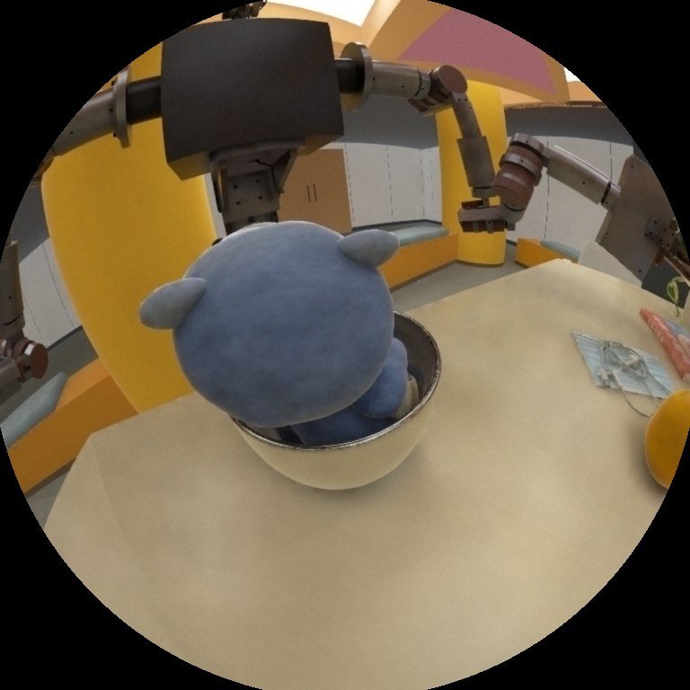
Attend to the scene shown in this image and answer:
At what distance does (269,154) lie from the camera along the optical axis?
1.012 feet

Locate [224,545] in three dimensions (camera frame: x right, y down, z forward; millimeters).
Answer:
(-66, 110, 90)

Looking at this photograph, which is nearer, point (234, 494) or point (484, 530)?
point (484, 530)

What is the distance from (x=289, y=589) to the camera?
0.07 meters

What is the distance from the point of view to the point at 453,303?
0.29 metres

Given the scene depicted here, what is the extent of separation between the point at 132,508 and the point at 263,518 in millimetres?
108

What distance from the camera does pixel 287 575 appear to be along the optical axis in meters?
0.08

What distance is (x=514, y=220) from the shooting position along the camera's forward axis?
377 millimetres

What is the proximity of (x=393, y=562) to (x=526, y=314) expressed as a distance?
304 mm

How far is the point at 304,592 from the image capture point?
72 mm

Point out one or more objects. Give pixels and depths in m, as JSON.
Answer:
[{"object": "blue plush toy", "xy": [330, 309], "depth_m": 0.044}, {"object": "white wired headphones", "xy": [614, 375], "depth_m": 0.132}]

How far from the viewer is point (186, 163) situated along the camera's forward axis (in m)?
0.25

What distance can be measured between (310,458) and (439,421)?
0.11m

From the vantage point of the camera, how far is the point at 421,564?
79mm

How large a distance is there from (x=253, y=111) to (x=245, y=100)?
0.087ft

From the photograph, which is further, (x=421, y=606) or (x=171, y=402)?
(x=171, y=402)

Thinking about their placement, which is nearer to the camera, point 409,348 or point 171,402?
point 409,348

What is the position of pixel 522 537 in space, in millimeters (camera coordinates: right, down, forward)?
(93, 101, 74)
